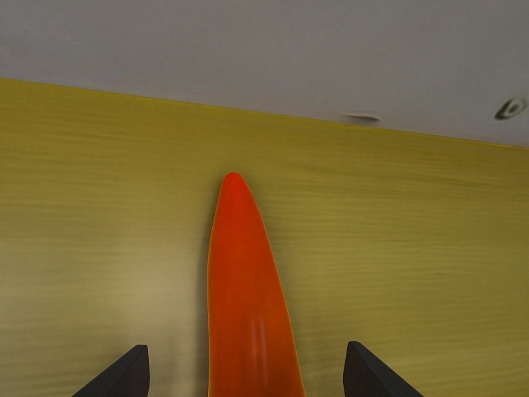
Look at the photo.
**How far apart are the fingertips and the red-orange carrot seen at <240, 322> (centimetres)?**
2

**How far ahead, along the approach direction, is the spot at <213, 300> from the gripper fingers (centimetres)?**
3

**In this image, how far are the gripper's fingertips from the spot at <502, 300> (centimetres)?**
18

**Is the gripper going to be short of the spot at <438, 169> even after moving 31 cm in the direction it points?**
nope

**What left-right shift would put the TCP in line with the spot at <438, 169> (centimetres)? Use signs: + is left.**
-12

